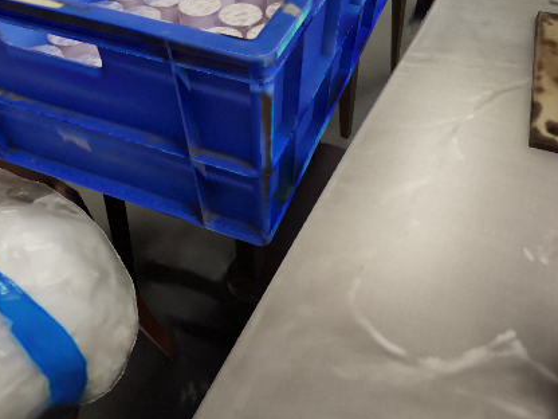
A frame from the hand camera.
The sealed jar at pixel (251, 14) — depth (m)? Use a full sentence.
The sealed jar at pixel (251, 14) is at a depth of 0.629 m.
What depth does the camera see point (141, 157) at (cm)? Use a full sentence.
Seen from the camera, point (141, 157) lies at a depth of 46.1 cm.
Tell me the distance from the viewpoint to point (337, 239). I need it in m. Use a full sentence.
The distance between the lens and point (337, 239) is 0.244 m.
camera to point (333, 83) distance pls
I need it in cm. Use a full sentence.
From the lens, point (333, 83) is about 62.2 cm away.
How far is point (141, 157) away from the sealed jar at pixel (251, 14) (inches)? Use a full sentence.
The actual distance between point (141, 157) and the sealed jar at pixel (251, 14) is close to 11.6 in.
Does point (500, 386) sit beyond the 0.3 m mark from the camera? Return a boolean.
False
